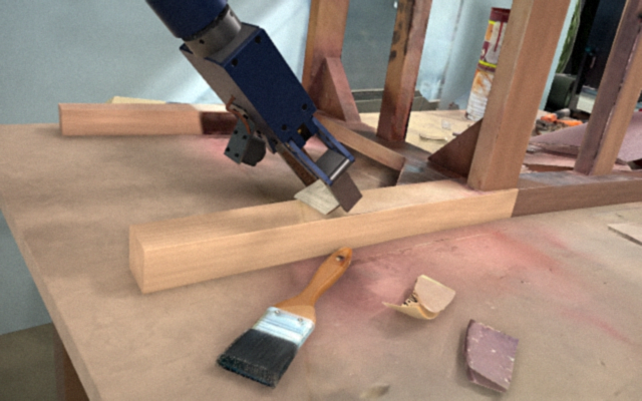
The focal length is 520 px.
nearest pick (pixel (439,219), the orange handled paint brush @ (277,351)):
the orange handled paint brush @ (277,351)
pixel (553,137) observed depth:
981 millimetres
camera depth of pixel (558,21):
572 millimetres
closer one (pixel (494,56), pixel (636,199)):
pixel (636,199)
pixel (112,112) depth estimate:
746 millimetres
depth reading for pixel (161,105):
806 millimetres
